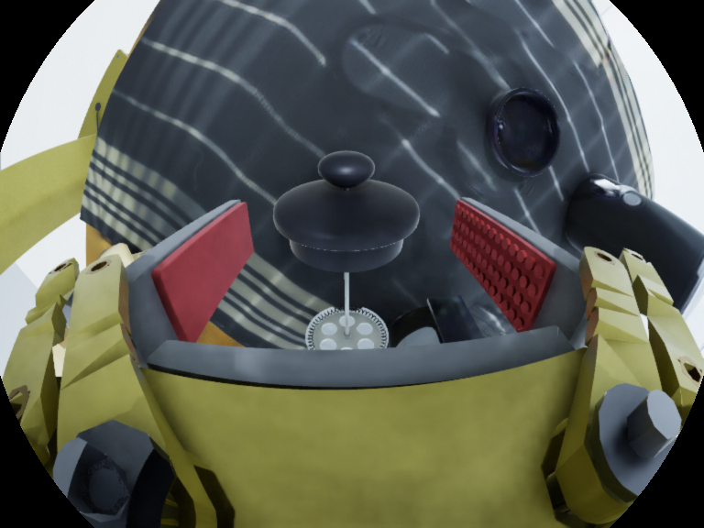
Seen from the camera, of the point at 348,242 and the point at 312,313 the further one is the point at 312,313.
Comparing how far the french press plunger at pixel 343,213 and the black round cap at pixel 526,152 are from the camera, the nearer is the french press plunger.
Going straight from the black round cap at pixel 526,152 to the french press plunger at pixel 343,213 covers 14.5 centimetres.
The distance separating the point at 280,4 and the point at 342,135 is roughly 9.7 centimetres.
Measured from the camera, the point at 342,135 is 13.9 centimetres away.
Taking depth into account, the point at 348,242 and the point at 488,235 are 5.0 centimetres apart.
